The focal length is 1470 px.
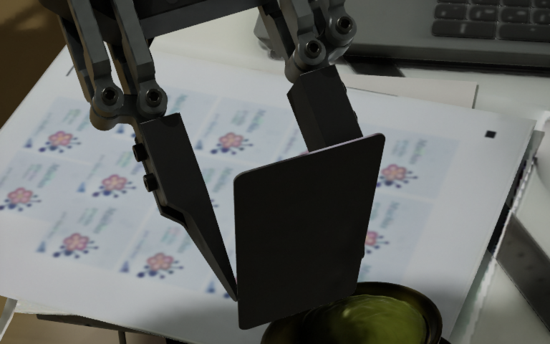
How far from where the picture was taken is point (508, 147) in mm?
817

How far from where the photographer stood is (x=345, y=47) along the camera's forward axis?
1.544 feet

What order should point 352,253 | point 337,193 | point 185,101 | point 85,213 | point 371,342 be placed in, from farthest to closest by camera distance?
point 185,101 → point 85,213 → point 371,342 → point 352,253 → point 337,193

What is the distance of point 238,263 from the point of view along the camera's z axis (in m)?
0.432

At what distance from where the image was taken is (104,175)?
2.724 ft

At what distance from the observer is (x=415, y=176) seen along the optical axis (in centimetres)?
80.8

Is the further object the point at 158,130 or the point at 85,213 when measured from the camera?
the point at 85,213

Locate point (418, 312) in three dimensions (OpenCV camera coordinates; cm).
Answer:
(5.9, 5.8, 60.4)

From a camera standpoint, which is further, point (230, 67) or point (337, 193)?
point (230, 67)

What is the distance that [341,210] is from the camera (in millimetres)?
432

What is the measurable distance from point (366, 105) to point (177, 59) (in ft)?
0.413

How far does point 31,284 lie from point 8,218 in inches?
2.09

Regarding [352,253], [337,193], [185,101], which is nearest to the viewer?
[337,193]

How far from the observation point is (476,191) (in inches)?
31.30

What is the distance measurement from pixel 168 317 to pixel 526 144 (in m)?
0.224

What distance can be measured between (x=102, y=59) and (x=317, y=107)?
6.9 cm

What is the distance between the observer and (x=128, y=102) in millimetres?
453

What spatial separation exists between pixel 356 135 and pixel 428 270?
310mm

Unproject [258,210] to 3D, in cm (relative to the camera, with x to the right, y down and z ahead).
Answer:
(-0.5, 1.1, 41.4)

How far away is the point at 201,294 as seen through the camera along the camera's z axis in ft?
2.489

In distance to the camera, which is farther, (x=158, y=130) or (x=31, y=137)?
(x=31, y=137)

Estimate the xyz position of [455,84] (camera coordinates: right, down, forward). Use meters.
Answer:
(0.107, -0.052, 0.866)

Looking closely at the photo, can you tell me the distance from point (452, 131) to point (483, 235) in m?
0.082
